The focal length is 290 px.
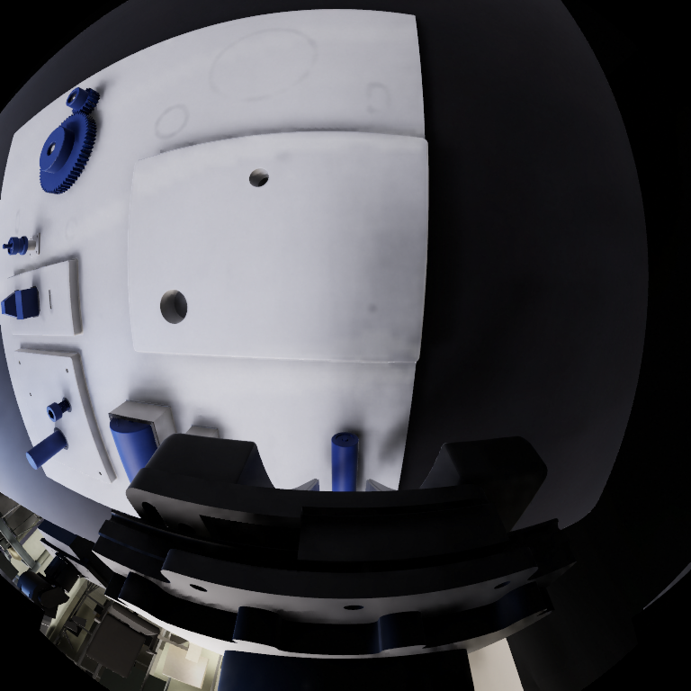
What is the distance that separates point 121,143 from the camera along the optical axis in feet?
0.36

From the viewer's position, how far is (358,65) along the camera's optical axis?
0.10 metres

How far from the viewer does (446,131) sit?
0.392 feet

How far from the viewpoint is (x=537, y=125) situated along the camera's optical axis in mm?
114

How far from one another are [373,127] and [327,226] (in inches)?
2.43

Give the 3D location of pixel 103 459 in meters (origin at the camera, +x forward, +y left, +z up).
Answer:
(0.157, 0.191, -0.089)

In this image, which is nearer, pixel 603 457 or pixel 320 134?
pixel 320 134

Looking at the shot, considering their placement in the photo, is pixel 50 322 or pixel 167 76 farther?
pixel 50 322

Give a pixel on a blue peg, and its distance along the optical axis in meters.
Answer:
(40, 454), 0.121 meters

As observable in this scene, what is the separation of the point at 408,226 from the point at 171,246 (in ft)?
0.36

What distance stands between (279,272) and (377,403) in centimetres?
8.3

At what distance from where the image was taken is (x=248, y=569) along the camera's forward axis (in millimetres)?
26

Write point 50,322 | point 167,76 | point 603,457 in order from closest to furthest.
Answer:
point 167,76 < point 50,322 < point 603,457

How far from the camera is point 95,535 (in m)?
0.21

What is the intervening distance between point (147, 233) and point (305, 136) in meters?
0.09

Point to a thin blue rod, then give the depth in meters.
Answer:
(344, 443), 0.144 meters

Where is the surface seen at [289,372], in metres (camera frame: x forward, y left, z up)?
(0.145, 0.029, -0.014)

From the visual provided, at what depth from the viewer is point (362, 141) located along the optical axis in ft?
0.34

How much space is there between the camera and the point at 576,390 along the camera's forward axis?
158 millimetres
